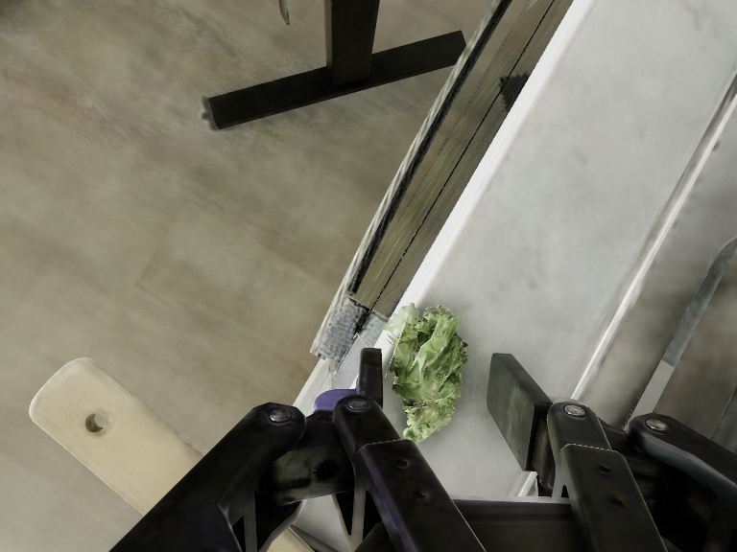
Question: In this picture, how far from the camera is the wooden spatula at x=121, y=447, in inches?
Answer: Approx. 6 inches.

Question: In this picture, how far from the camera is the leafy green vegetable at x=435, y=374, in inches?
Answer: Approx. 6 inches.

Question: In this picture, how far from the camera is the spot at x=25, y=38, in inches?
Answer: Approx. 43 inches.

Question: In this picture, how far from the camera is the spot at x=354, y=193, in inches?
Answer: Approx. 45 inches.

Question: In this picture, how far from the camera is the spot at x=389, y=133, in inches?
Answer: Approx. 45 inches.

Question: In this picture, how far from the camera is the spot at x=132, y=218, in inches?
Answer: Approx. 43 inches.

